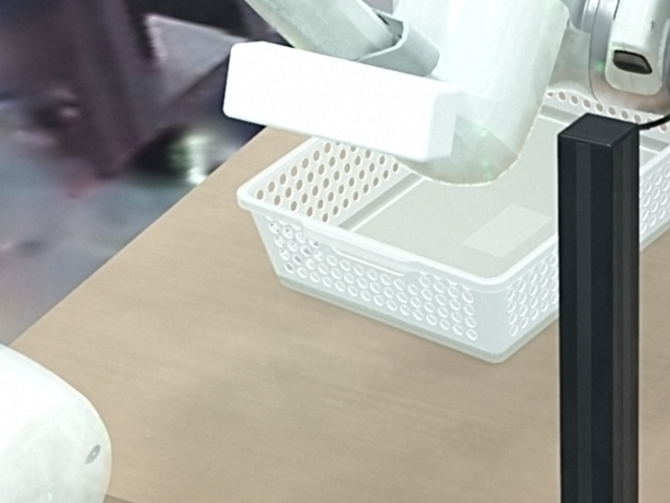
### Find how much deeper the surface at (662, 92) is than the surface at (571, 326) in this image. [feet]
Approximately 2 feet.

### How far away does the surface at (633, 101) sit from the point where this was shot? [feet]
Maybe 6 feet.

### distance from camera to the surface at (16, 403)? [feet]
It's about 5 feet away.

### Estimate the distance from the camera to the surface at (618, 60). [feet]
Looks like 6 feet.

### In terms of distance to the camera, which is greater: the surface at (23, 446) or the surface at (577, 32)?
The surface at (577, 32) sits farther back.

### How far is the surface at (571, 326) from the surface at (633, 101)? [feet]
Approximately 2 feet.

